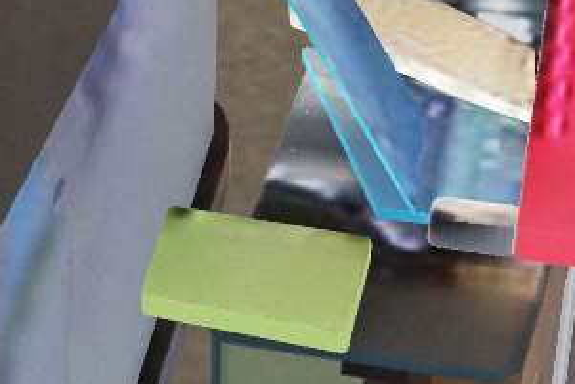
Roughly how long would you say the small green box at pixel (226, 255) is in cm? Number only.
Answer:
6.9
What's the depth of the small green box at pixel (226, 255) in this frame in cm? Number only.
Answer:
81.2
